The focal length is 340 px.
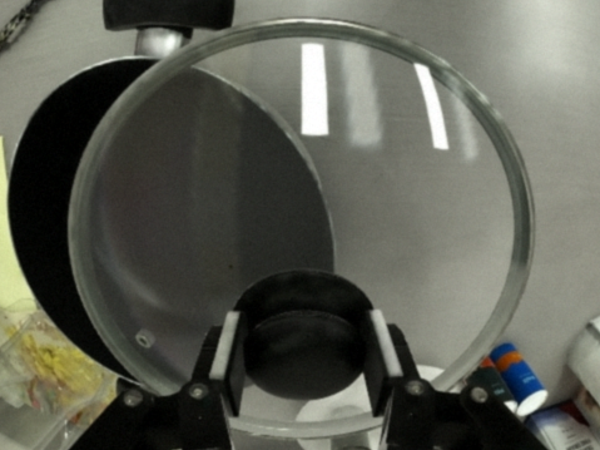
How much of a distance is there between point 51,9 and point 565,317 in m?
0.701

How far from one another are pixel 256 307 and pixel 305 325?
2.7 centimetres

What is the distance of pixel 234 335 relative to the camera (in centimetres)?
10.8

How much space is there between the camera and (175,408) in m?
0.082

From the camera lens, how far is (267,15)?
0.232 meters

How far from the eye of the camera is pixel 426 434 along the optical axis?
69 millimetres

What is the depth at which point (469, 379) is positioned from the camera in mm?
321

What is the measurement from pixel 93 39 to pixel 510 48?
38.6 cm

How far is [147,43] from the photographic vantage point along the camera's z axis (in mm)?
153

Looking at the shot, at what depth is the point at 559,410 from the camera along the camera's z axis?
1.268ft

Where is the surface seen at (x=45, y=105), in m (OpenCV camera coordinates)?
(-0.166, -0.074, 0.163)

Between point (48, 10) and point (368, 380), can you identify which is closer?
point (368, 380)

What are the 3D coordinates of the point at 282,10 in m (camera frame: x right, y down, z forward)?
(-0.014, -0.171, 0.230)

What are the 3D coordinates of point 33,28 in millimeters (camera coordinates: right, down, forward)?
(-280, -198, 226)

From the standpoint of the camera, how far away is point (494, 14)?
22.2 centimetres

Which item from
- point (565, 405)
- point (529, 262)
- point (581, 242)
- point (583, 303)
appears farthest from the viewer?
point (565, 405)

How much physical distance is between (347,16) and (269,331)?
0.241m

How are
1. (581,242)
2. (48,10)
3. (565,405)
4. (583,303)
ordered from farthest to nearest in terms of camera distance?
(565,405) → (583,303) → (581,242) → (48,10)

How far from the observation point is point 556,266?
1.010 ft

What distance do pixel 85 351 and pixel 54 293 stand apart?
0.056 m

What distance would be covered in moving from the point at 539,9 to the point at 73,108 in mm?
416

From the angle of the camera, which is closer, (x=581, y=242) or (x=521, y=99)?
(x=521, y=99)

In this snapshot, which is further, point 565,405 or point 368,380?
point 565,405
